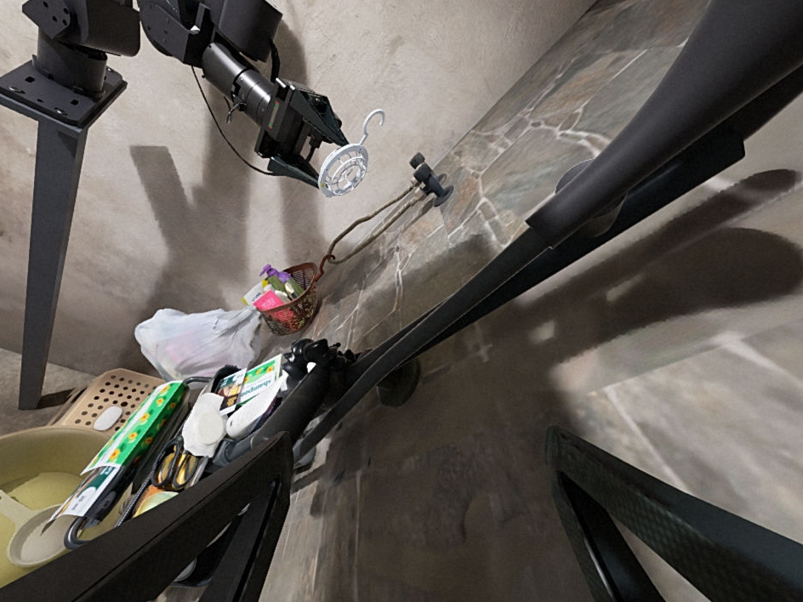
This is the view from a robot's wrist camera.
What left-right shift would put the TCP in line with the spot at pixel (360,583)? Answer: 0.037m left, more or less.
how much to nudge the hand left or right for the spot at pixel (705,29) Answer: Around 0.101m right.
My fingers need to get to the spot at pixel (465,480). Left or right, up or down, forward or back, by how much each? Answer: Looks like 0.042m right, 0.108m down and 0.081m forward.
Along the approach axis only, how far from the fingertips to the spot at pixel (360,583)? Answer: It's 0.073m.
Tell me how much farther the gripper must advance to line up with the spot at pixel (705,29). Answer: I'd say 0.042m.
